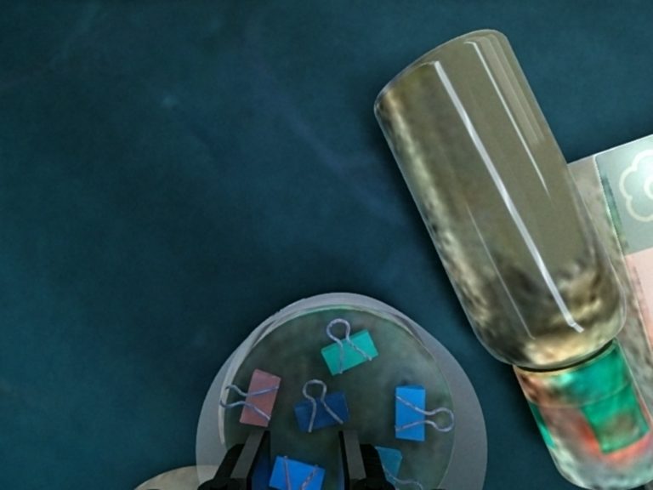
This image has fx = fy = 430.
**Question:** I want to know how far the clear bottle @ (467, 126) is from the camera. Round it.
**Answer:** About 15 centimeters from the camera.

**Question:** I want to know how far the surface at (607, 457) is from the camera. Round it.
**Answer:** About 16 centimeters from the camera.

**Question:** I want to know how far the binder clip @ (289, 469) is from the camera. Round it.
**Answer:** About 16 centimeters from the camera.

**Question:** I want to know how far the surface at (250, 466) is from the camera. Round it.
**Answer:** About 13 centimeters from the camera.

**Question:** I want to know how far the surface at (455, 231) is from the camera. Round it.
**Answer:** About 17 centimeters from the camera.

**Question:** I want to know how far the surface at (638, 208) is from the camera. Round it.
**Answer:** About 18 centimeters from the camera.

